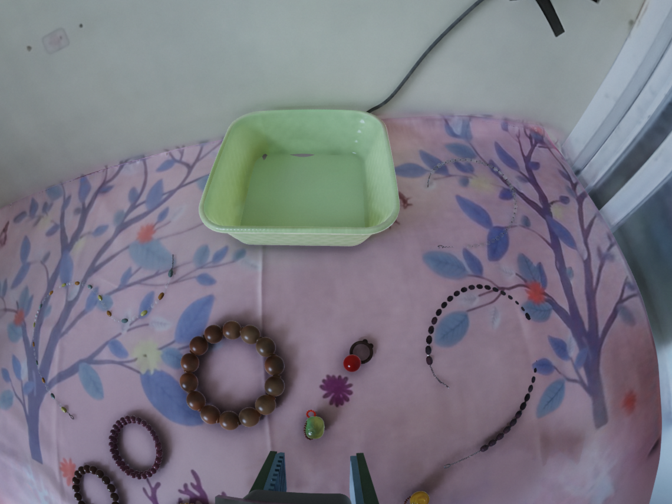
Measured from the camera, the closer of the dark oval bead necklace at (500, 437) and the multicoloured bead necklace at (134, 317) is the dark oval bead necklace.
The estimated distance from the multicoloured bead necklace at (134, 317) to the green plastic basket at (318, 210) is 21.6 centimetres.
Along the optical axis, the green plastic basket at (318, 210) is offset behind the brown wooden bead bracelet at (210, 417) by 11.3 centimetres.
